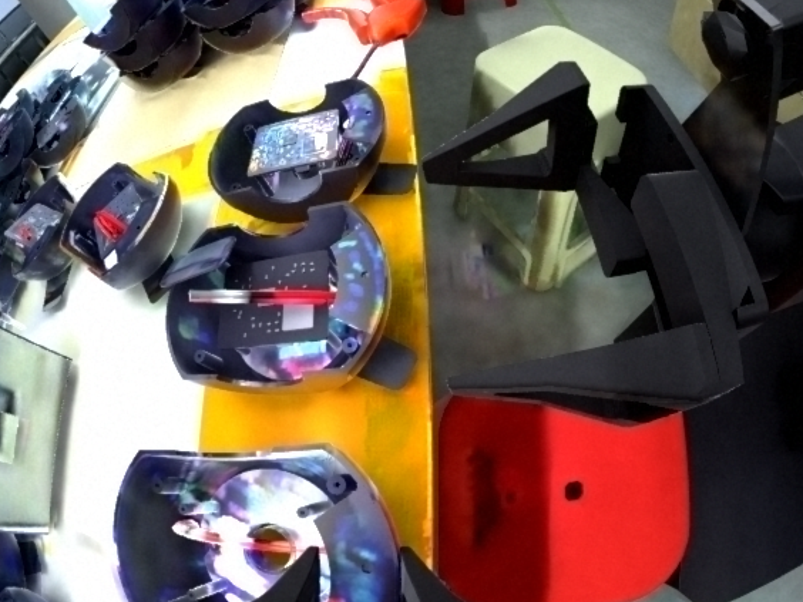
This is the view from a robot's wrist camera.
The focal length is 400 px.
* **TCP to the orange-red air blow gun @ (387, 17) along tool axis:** 0.192 m.
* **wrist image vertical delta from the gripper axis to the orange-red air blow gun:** Up 0.280 m.
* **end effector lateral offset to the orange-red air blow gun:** Right 0.022 m.
